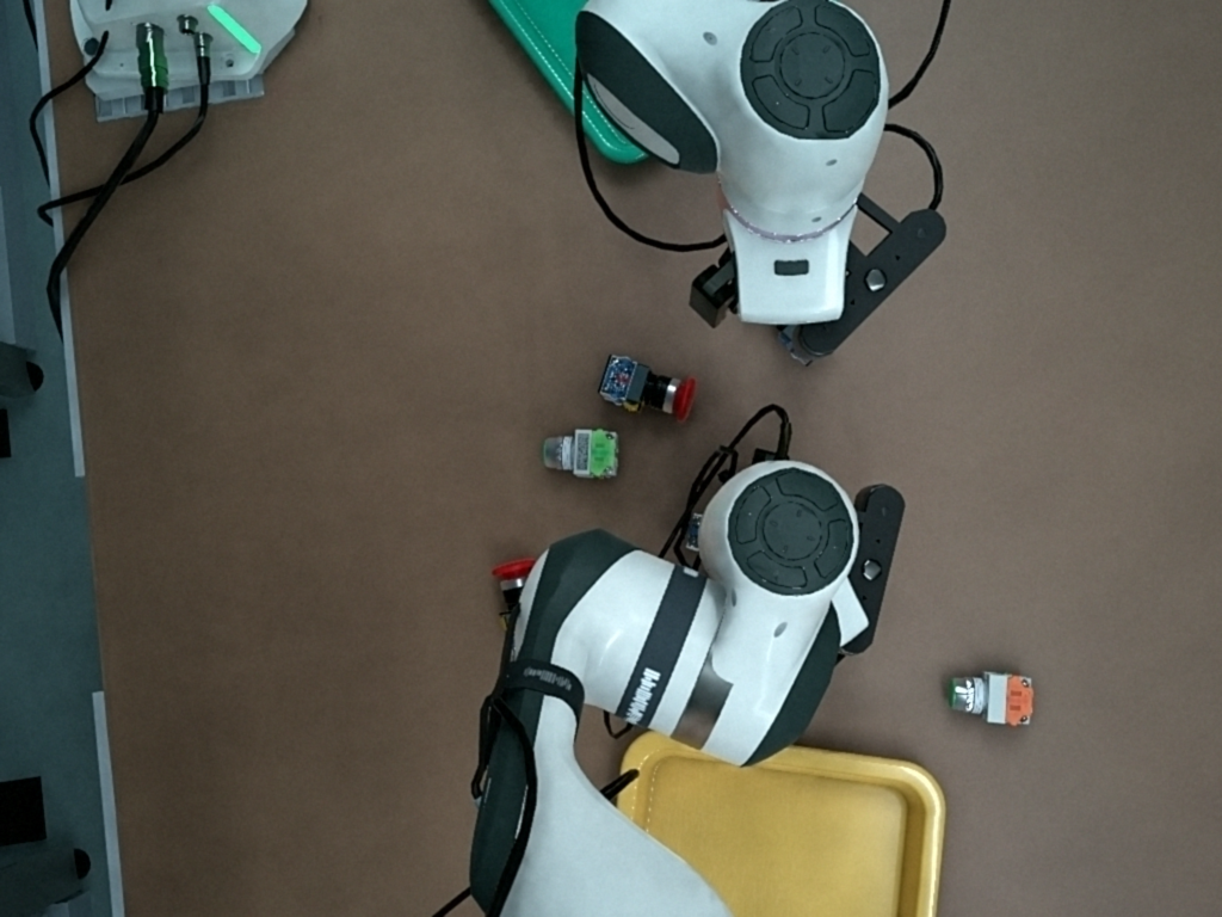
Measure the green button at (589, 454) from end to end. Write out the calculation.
Physical size: about 6.3 cm
Endpoints: (544, 454), (617, 454)
Apparent size = 617 - 544 = 73 px
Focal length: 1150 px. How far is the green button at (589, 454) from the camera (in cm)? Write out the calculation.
Depth = focal length * physical size / apparent size = 1150 * 6.3 / 73 = 99.2 cm
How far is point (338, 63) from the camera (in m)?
1.06
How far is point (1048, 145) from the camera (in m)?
1.00
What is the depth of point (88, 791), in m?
1.76
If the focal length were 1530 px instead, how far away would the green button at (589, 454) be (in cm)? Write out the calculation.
Depth = focal length * physical size / apparent size = 1530 * 6.3 / 73 = 132.0 cm
